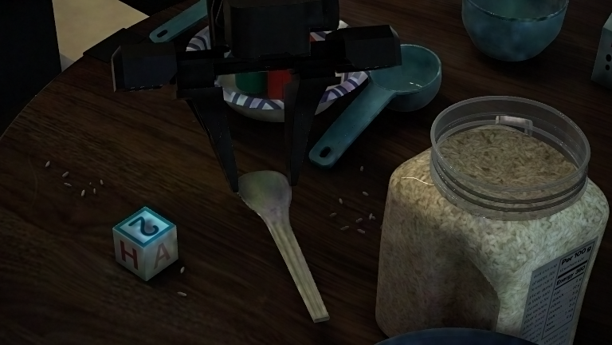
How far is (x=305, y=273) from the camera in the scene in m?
0.653

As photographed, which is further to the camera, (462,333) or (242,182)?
(242,182)

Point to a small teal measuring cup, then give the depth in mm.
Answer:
[416,92], 827 mm

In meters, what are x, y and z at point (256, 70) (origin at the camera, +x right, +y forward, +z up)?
(-0.033, 0.703, 0.067)

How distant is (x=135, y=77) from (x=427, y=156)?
191mm

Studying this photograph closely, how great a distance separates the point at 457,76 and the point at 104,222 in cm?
33.2

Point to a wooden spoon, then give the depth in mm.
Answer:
[256,193], 715 mm

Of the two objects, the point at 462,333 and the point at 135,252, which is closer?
the point at 462,333

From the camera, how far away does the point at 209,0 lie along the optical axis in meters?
0.693

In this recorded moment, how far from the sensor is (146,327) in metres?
0.669

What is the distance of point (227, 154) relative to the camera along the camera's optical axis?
0.696m

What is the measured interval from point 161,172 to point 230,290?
13.4 centimetres

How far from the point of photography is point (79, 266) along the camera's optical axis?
71.0 centimetres

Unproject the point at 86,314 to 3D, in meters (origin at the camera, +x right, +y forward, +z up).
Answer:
(-0.139, 0.676, -0.090)

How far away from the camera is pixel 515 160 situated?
0.607 meters

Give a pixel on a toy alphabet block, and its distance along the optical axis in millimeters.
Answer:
(133, 237), 689 millimeters

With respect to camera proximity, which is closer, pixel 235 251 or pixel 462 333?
pixel 462 333

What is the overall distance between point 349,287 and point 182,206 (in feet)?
0.463

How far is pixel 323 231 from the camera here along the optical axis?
744mm

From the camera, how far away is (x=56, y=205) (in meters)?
0.758

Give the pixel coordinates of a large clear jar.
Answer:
(510, 168)
